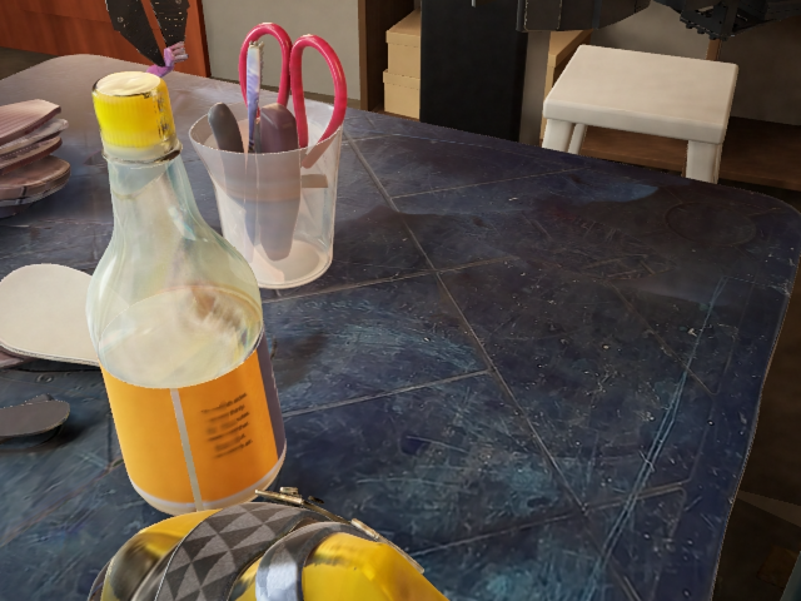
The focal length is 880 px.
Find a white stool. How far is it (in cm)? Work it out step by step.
Position in the image: (680, 112)
Endpoints: (550, 90), (727, 124)
Size in pixels = sqrt((727 - 550)**2 + (124 - 90)**2) = 180 px
True size ~ 31.5 cm
Distance from the camera = focal length * true size / size in pixels = 880 * 31.5 / 180 = 154.0 cm
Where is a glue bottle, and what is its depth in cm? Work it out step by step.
Position in the image: (180, 452)
Endpoints: (92, 340), (262, 309)
Size in pixels = sqrt((262 - 92)**2 + (340 - 309)**2) = 173 px
True size ~ 8.5 cm
Distance from the camera = focal length * true size / size in pixels = 880 * 8.5 / 173 = 43.2 cm
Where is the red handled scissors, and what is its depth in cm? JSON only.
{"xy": [294, 54], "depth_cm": 63.8}
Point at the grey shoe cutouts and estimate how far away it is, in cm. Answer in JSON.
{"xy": [54, 412], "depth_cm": 55.9}
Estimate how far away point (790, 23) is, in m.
2.195
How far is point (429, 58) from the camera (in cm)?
121.3
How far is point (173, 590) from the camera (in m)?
0.377
